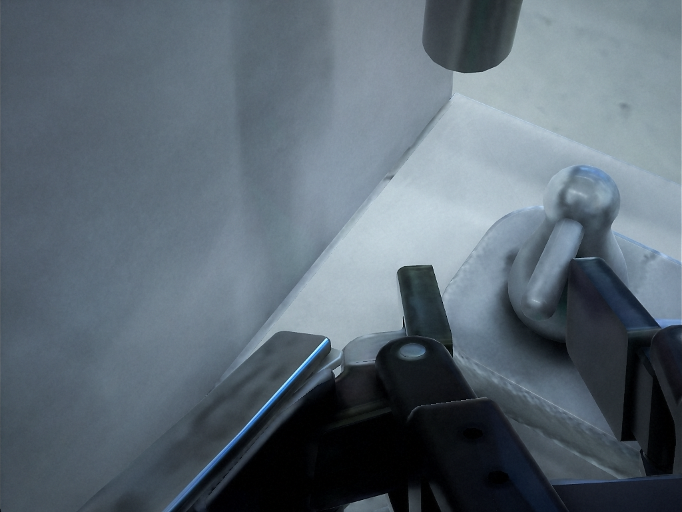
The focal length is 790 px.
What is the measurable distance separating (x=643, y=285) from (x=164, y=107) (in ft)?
0.440

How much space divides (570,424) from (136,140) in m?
0.123

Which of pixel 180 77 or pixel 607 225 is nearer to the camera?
pixel 180 77

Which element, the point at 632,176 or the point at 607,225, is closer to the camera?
the point at 607,225

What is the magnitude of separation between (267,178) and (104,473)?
0.083m

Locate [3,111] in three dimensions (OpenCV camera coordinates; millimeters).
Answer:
(-52, -22, 122)

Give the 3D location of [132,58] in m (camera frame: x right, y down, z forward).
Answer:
(-0.037, -0.035, 0.141)

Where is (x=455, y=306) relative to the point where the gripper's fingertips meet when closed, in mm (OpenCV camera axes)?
(-3, 4, 42)

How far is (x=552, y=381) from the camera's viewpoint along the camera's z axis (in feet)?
0.656

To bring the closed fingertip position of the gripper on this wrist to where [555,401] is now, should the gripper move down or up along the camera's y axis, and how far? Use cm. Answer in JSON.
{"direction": "down", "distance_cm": 2.7}

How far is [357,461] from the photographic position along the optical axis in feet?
0.397

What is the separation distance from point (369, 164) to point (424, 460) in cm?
16.1

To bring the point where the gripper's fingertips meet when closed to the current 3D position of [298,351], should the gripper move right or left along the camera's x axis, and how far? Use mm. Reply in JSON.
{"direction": "left", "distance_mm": 40}

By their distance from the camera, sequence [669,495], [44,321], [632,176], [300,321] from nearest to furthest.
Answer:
[669,495] < [44,321] < [300,321] < [632,176]

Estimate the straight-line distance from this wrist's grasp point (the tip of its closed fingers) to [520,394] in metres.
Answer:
0.040

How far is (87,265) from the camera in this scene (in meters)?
0.156

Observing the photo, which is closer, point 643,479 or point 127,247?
point 643,479

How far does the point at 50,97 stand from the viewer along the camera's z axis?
0.129 meters

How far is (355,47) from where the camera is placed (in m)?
0.208

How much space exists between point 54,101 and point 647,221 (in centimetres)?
18.3

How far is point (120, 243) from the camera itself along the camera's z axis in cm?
16.1

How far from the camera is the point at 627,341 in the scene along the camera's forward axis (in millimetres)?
133

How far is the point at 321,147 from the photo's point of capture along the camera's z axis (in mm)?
216

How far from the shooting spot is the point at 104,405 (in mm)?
183

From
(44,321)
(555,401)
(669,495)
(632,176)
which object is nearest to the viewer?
(669,495)

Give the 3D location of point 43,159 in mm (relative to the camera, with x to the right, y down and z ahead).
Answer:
(-50, -16, 134)

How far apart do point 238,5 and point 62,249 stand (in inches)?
2.33
